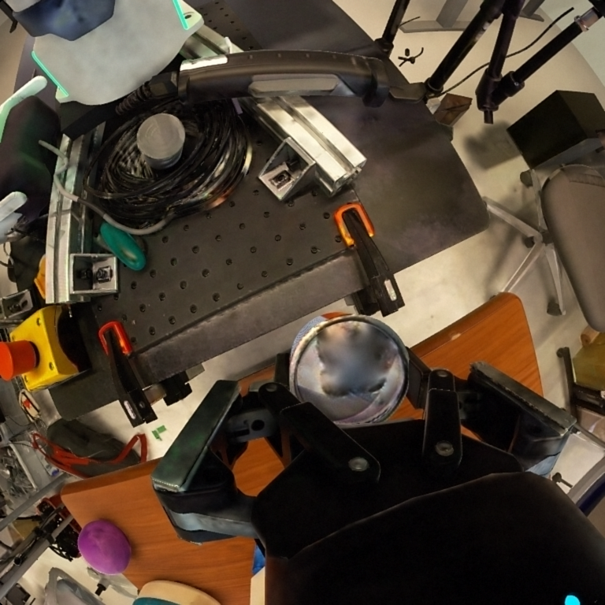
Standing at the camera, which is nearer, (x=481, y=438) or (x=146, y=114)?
(x=481, y=438)

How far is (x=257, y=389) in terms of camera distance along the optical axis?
0.127 metres

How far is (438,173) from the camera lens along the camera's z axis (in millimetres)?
290

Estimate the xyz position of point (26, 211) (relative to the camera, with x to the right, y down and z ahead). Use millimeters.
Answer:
(-331, -109, 229)

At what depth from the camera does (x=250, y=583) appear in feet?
0.761

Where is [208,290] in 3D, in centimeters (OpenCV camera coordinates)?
(-8.8, -1.1, 26.6)

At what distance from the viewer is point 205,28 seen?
22.8cm

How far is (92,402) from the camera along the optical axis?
27.4 centimetres

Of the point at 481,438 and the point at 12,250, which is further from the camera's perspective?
the point at 12,250

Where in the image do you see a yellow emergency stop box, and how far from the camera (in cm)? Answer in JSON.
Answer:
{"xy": [61, 348], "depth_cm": 23.4}

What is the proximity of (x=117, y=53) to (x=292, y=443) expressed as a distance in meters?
0.317

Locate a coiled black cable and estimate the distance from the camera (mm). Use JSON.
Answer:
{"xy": [195, 121], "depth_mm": 254}

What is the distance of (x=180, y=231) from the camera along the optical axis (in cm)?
26.5

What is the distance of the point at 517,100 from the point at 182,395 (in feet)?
6.529

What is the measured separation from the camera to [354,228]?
254 millimetres

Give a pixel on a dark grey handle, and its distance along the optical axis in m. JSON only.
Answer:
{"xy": [283, 76], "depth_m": 0.200}

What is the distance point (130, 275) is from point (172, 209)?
83 mm

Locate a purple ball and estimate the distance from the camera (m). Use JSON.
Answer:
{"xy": [96, 542], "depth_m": 0.182}

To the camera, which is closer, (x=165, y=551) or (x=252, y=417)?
(x=252, y=417)

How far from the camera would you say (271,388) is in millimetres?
117

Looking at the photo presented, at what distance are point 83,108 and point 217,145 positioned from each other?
0.164 m
